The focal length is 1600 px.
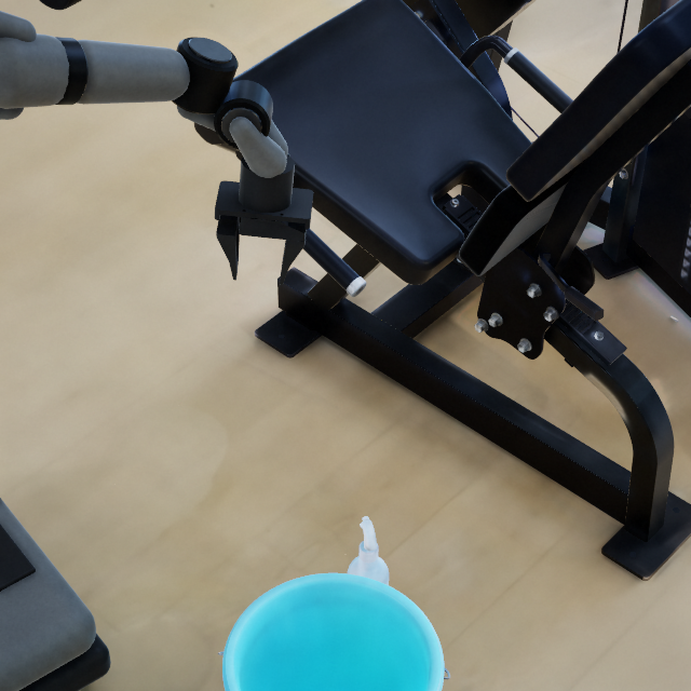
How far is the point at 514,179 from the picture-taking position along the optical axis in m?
2.386

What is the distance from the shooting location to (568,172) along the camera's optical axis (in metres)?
2.460

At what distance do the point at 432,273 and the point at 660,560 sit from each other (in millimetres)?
663

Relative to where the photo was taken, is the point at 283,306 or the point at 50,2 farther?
the point at 283,306

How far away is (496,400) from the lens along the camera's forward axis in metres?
2.971

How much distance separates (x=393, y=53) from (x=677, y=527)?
98.3cm

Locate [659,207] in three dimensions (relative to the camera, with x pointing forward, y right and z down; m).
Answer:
(3.164, 0.619, -0.272)

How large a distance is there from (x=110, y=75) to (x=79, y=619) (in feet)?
3.893

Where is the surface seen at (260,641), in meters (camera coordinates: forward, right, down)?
(2.440, -0.129, 0.451)

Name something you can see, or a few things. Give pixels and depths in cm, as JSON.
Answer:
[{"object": "black side handle", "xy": [338, 274], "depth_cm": 253.1}, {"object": "black adjustment lever", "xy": [543, 260], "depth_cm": 253.2}]

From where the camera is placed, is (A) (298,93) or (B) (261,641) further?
(A) (298,93)

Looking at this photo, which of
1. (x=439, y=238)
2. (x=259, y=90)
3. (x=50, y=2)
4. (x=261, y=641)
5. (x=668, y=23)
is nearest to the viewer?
(x=259, y=90)

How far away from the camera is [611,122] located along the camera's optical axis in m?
2.232

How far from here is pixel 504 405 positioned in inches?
116.57

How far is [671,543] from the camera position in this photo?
283.8 centimetres

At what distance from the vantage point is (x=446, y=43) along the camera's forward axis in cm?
300.0

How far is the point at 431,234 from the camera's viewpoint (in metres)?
2.638

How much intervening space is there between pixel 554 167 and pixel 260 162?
0.771 meters
